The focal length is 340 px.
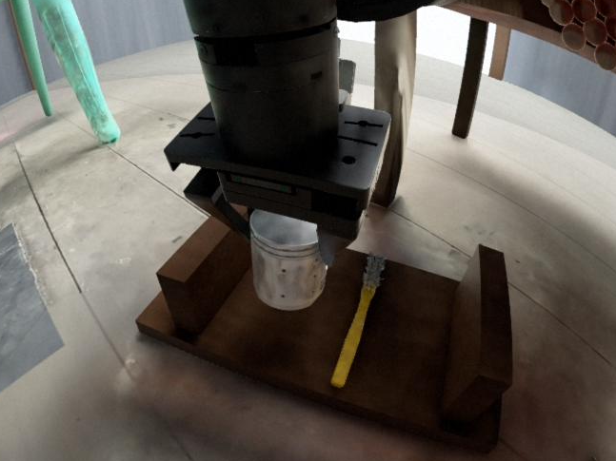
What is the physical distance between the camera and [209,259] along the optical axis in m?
0.239

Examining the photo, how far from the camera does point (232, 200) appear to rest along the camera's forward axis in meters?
0.162

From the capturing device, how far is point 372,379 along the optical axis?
9.15 inches

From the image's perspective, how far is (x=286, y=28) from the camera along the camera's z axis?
3.91 inches

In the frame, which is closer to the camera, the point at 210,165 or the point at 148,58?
the point at 210,165

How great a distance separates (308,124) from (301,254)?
0.091m

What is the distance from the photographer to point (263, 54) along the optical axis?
10.5 centimetres

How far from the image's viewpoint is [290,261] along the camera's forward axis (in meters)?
0.206

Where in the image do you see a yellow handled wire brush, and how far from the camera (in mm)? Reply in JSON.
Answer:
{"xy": [340, 367], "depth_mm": 233}

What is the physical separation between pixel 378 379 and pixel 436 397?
0.049m

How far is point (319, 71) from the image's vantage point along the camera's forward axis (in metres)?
0.118

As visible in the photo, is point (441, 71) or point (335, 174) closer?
point (335, 174)

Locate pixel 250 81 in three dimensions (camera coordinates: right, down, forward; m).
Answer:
(-0.018, -0.054, 0.113)

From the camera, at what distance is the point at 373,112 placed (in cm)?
16.8

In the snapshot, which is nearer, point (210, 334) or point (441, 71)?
point (210, 334)

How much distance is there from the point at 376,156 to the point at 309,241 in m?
0.075

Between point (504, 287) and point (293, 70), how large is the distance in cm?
21.4

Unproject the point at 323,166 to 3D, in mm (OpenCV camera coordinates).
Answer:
(7, -27, 140)
